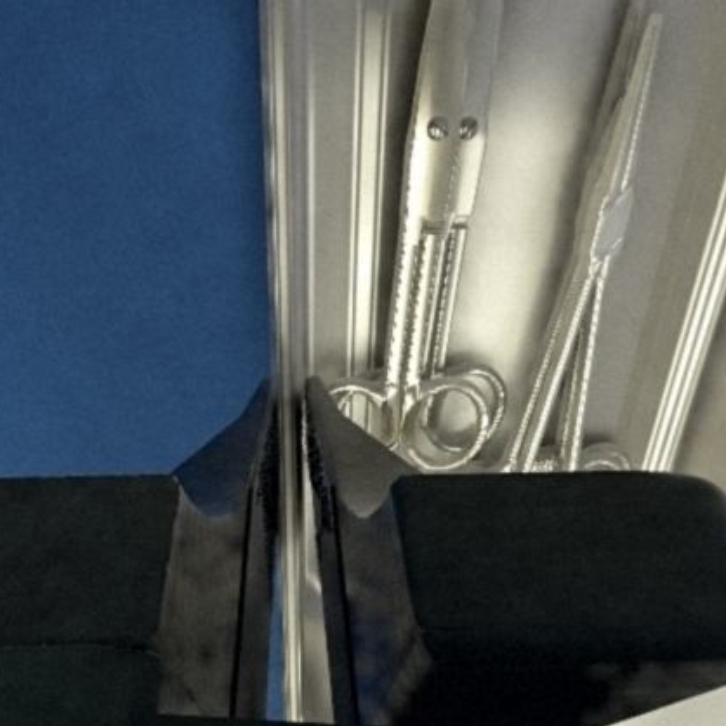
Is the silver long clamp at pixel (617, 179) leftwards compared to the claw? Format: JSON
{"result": false}
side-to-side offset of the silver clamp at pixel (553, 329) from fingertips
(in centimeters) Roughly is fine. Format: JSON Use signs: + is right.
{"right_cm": 7}
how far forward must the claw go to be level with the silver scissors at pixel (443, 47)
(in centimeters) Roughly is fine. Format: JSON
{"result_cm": 4}
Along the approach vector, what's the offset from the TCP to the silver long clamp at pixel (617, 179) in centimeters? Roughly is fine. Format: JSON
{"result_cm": 4}
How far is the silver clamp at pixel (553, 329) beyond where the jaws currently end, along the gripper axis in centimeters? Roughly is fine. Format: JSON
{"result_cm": 2}
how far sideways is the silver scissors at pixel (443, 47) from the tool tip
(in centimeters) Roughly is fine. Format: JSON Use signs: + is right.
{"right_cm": 3}
